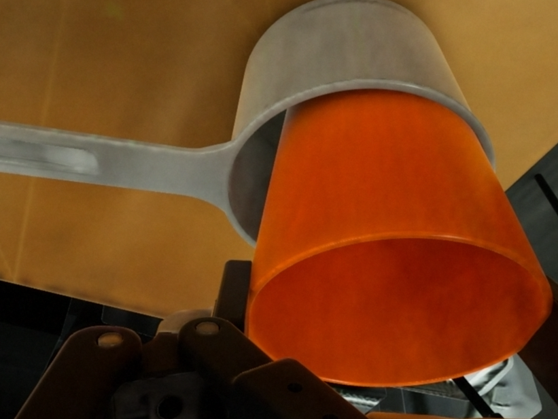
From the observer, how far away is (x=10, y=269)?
1.042 feet

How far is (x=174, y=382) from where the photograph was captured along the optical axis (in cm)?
10.9

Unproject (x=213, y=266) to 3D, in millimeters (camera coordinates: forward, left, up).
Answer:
(316, 36, -32)

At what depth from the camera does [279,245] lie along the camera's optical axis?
13.5cm

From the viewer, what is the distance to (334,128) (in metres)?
0.153

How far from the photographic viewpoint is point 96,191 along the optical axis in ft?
0.892

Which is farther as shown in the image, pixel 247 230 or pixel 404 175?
pixel 247 230

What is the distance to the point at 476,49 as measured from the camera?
0.217 meters

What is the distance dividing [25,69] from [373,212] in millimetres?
162

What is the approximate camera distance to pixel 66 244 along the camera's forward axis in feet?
0.989

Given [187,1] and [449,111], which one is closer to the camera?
[449,111]

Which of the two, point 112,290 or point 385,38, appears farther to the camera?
point 112,290

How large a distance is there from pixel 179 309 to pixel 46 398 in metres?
0.261

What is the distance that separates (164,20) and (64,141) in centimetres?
6.3

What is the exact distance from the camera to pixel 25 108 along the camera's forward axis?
236 millimetres

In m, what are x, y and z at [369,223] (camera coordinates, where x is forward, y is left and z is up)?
(0.123, -0.019, -0.003)

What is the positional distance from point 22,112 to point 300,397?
0.198 meters
